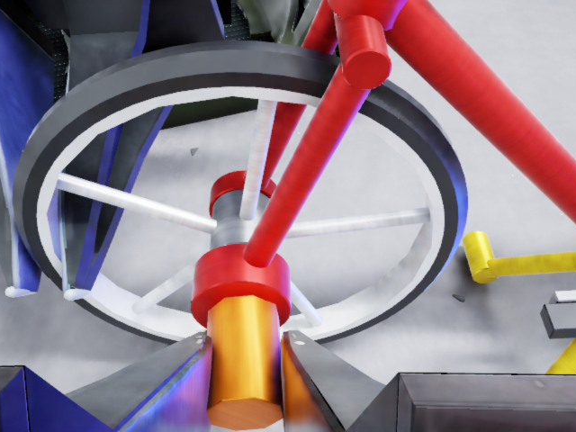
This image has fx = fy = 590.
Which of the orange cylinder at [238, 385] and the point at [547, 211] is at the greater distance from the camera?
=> the point at [547, 211]
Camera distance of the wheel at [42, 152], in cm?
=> 10.9 cm
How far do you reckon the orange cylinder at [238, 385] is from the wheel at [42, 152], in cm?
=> 5.6 cm
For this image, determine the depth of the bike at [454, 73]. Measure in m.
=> 0.098 m
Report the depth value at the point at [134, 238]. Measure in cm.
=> 21.0 cm
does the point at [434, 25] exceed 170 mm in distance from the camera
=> no
